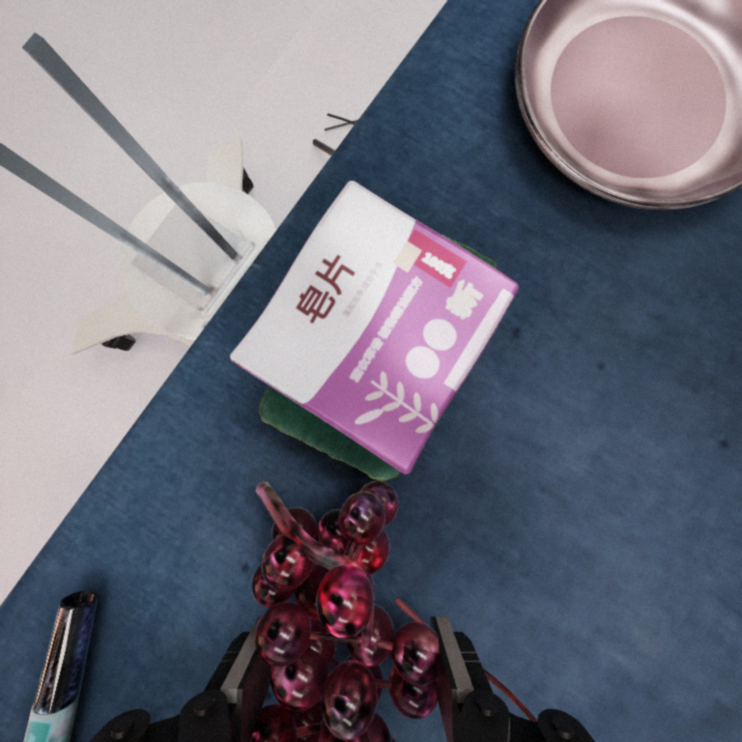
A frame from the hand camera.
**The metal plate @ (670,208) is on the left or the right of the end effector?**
right

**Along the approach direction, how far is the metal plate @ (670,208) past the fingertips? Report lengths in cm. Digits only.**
1.2

